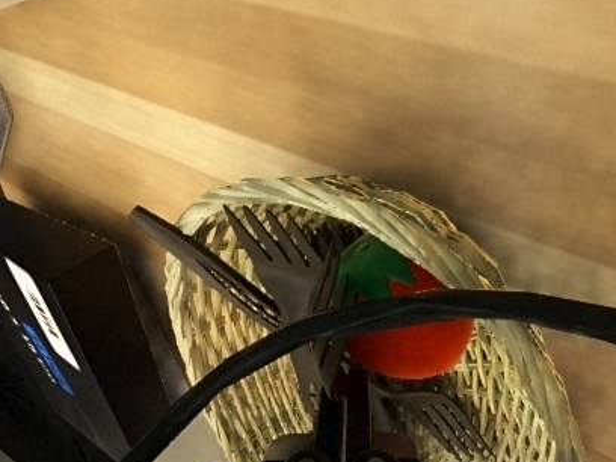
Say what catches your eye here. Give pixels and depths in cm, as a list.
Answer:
- black box [30, 277]: 28.3 cm

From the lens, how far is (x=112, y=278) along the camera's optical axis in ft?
0.977

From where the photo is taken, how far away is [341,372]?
16.2cm

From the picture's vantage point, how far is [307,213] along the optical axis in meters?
0.184

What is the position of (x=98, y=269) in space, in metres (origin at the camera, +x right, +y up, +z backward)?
(-0.107, -0.020, -0.289)

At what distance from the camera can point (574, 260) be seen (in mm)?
155

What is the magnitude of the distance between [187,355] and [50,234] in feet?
0.448

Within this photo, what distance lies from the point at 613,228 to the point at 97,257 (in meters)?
0.242

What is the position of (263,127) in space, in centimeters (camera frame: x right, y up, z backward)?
(-1.6, 4.0, -21.0)

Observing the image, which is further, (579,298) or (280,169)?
(280,169)

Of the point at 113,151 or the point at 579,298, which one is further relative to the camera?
the point at 113,151

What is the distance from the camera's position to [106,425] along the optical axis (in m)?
0.352

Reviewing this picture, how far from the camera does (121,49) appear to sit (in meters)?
0.240

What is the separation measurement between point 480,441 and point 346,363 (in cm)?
6.9

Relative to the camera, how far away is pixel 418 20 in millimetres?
149

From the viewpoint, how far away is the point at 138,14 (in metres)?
0.222

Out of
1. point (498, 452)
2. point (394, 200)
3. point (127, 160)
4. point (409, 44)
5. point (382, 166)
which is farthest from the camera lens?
point (127, 160)

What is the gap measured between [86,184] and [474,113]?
246mm
